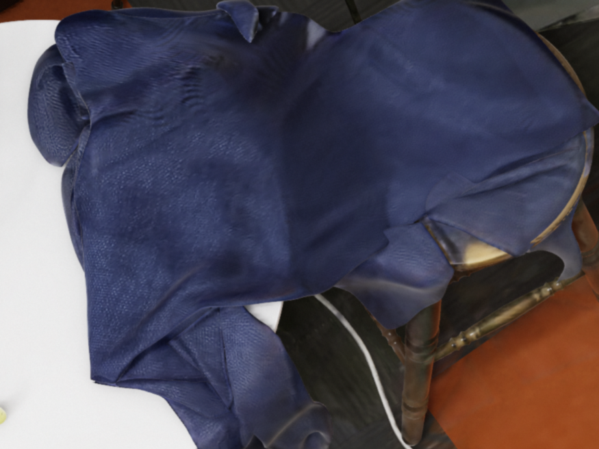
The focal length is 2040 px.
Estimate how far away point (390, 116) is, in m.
2.512
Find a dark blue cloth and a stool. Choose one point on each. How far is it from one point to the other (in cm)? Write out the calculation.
Dark blue cloth: at (356, 117), depth ≈ 249.5 cm
Stool: at (418, 378), depth ≈ 281.5 cm
Offset across the image ≈ 33.5 cm
Depth offset = 281.5 - 249.5 = 32.0 cm
Straight-line distance = sqrt(offset across the image^2 + depth offset^2) = sqrt(33.5^2 + 32.0^2) = 46.3 cm
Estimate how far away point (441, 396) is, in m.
3.047
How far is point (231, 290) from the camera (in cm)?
229.2
